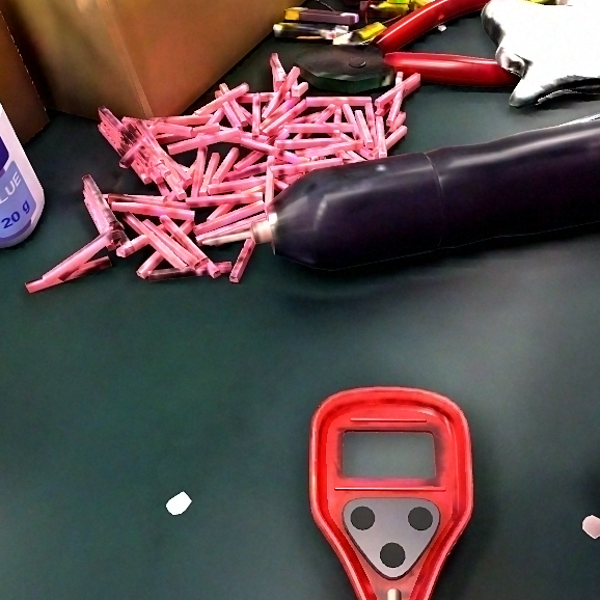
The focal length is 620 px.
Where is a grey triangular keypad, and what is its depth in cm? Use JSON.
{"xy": [391, 533], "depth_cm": 15.9}
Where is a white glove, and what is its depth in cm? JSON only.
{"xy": [588, 31], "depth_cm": 29.0}
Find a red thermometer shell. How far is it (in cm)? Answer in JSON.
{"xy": [436, 460], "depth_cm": 17.2}
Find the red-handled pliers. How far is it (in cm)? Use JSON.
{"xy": [349, 67], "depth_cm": 27.4}
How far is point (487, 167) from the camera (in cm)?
19.8
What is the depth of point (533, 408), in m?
0.186
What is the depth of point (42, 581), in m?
0.156
